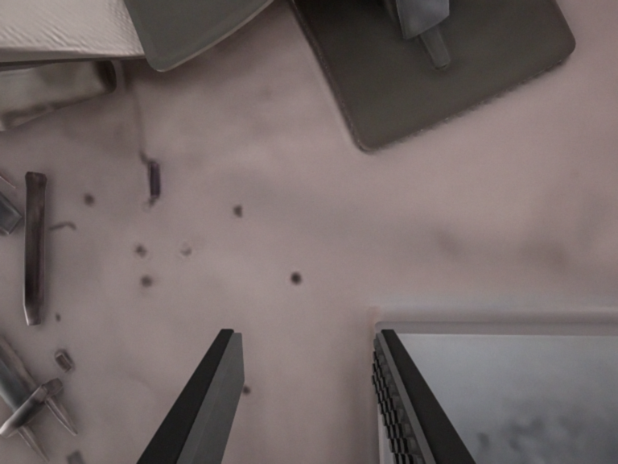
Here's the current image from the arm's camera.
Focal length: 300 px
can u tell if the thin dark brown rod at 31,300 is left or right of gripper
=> left
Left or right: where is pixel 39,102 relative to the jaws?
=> left
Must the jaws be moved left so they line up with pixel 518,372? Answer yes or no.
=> no
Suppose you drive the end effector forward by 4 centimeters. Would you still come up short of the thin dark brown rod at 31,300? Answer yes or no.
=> yes
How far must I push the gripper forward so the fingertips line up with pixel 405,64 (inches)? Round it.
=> about 3 inches
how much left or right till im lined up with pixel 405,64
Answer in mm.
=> 52 millimeters to the right
